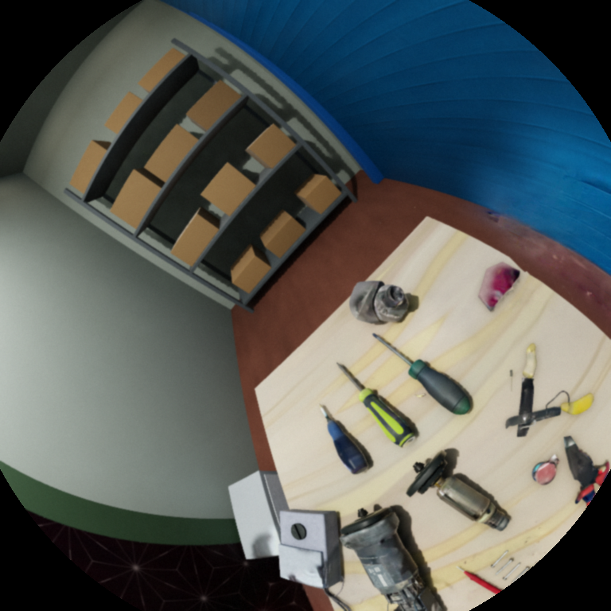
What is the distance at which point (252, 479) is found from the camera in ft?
2.462

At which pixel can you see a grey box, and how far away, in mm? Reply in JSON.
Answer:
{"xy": [304, 528], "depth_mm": 276}

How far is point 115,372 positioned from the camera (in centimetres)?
86.2

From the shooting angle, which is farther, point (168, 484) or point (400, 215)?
point (400, 215)

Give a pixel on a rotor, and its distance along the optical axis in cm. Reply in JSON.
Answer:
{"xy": [477, 506], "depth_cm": 15.8}

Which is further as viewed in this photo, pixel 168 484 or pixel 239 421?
pixel 239 421

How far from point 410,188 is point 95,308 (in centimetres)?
205.4

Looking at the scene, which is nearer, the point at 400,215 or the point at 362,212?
the point at 400,215

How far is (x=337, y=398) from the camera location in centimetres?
43.1

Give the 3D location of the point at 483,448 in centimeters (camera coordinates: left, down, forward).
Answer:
(-24.0, 19.3, 21.8)

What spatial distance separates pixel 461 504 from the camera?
17.1 cm

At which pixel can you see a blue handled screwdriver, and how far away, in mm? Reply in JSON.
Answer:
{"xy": [340, 441], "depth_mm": 345}

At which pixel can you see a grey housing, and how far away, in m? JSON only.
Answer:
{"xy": [367, 297], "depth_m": 0.408}

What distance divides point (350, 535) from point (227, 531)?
82.7cm

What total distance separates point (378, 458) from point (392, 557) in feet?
0.550

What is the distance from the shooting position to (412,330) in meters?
0.391

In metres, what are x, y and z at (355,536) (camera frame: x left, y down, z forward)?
(-0.065, 0.303, 0.204)

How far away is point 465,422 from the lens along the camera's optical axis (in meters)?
0.256

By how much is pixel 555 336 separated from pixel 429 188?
1310mm

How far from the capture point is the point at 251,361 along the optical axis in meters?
1.617

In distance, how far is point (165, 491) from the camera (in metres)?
0.630
